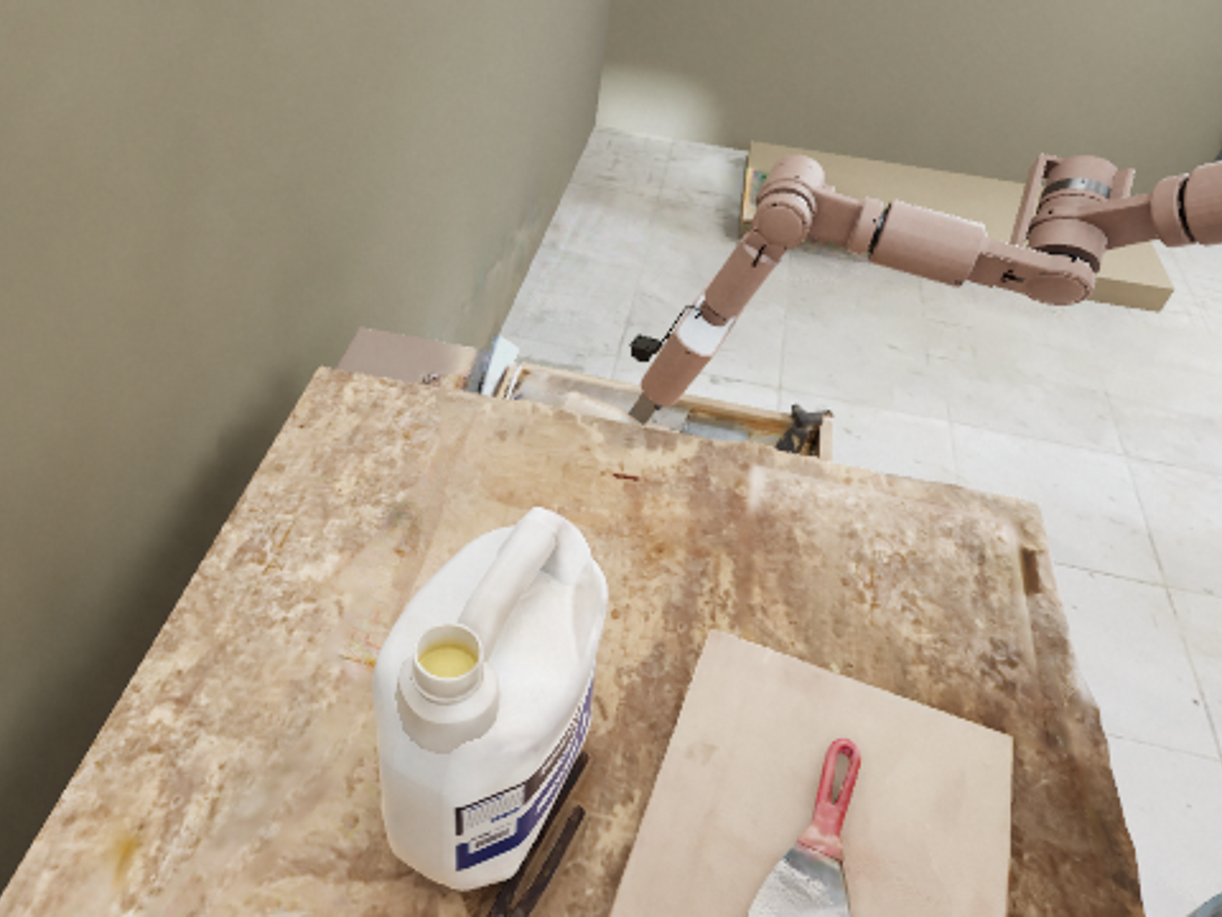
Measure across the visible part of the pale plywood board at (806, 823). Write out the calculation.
Physical size: about 29.2 cm
Endpoints: (659, 771), (1007, 895)
Size in pixels = sqrt((1007 - 659)^2 + (895 - 771)^2) = 369 px
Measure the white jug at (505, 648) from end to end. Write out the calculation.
Physical size: about 27.8 cm
Endpoints: (401, 857), (568, 522)
Size in pixels = sqrt((568 - 401)^2 + (857 - 522)^2) = 374 px
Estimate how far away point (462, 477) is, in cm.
109.8
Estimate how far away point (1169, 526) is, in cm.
239.1
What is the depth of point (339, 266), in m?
1.43
